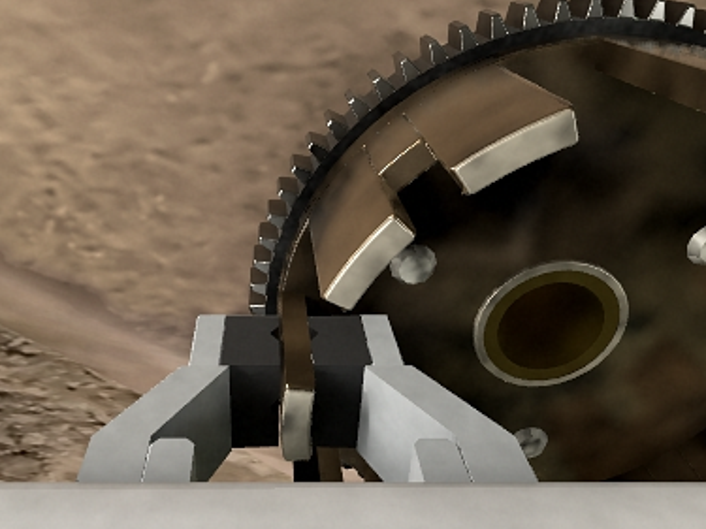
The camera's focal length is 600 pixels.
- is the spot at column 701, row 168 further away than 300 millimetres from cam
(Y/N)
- N
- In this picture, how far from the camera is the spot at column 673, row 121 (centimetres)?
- Estimated at 10.8 centimetres.
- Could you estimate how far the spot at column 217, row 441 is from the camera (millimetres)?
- 95 millimetres.
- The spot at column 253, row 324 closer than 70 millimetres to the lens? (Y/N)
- N
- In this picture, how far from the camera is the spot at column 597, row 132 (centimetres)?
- 10.7 centimetres or so.
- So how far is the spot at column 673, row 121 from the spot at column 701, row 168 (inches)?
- It's about 0.4 inches.
